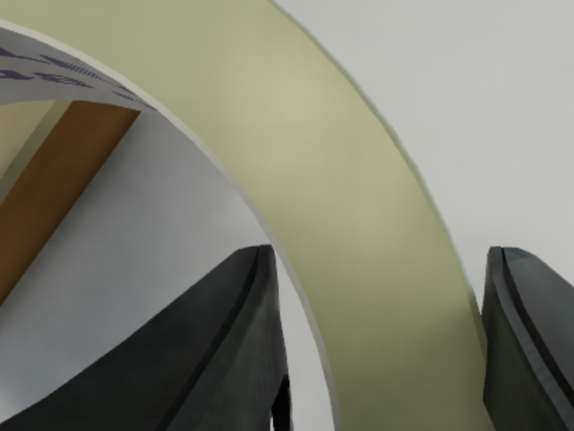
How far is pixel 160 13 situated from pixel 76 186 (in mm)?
260

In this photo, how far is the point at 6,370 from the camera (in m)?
0.336

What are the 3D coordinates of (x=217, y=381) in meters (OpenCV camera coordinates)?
(-0.004, 0.009, 0.054)

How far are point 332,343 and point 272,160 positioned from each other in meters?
0.015

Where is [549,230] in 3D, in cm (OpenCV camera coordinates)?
(9.2, 0.5, 31.8)

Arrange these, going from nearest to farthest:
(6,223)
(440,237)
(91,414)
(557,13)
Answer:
(91,414) → (440,237) → (6,223) → (557,13)

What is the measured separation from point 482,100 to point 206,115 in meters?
0.263

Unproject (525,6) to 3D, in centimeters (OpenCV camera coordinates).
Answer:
(8.5, -7.5, 32.2)

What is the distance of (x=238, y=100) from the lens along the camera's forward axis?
0.239 ft

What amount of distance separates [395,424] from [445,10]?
0.899 feet

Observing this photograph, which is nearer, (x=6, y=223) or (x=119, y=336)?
(x=6, y=223)

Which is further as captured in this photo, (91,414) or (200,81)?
(200,81)

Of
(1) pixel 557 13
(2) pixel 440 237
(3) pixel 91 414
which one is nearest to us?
(3) pixel 91 414

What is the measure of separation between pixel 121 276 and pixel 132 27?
26.6 centimetres

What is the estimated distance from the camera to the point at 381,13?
1.075ft

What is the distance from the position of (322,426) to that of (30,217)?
0.396ft

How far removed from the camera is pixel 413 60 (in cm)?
32.6

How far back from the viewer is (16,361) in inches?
13.24

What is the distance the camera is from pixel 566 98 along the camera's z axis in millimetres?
319

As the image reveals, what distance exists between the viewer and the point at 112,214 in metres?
0.335

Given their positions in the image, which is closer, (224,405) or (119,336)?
(224,405)

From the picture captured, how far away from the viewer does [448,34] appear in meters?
0.325

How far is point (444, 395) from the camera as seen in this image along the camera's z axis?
70mm
